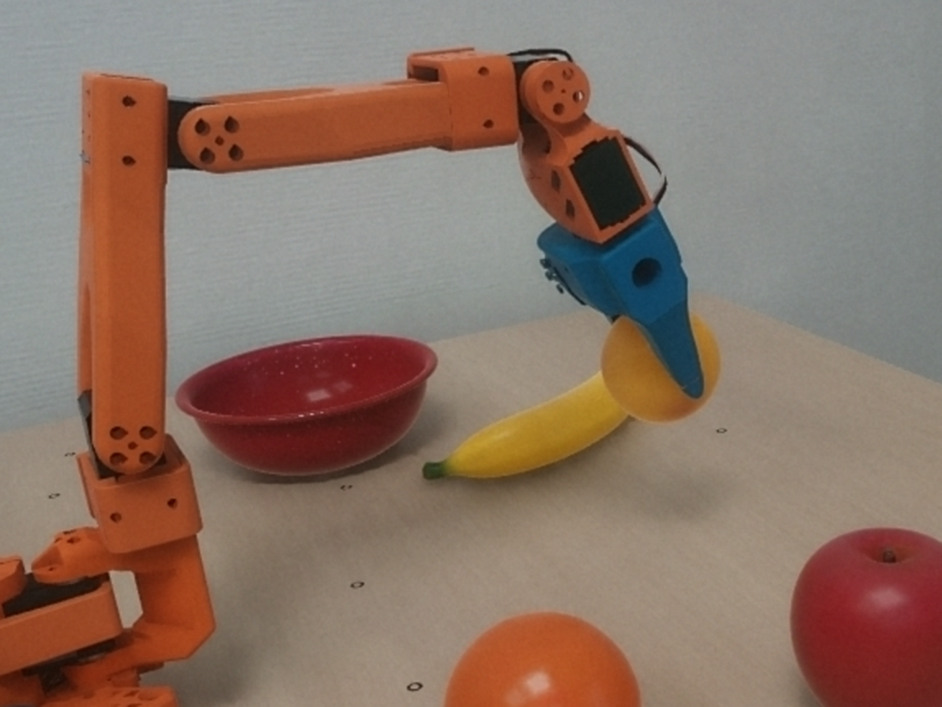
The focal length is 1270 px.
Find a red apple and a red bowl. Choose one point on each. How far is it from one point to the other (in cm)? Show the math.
Red apple: at (923, 638), depth ≈ 46.2 cm
Red bowl: at (379, 383), depth ≈ 88.0 cm
Offset in the image plane ≈ 31.1 cm
Depth offset = 88.0 - 46.2 = 41.8 cm
Total distance = sqrt(offset in the image plane^2 + depth offset^2) = sqrt(31.1^2 + 41.8^2) = 52.1 cm
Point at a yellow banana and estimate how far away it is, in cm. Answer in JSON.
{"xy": [511, 443], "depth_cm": 75.5}
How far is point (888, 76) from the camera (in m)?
1.235
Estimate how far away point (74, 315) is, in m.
0.955
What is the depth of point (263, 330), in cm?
102.4
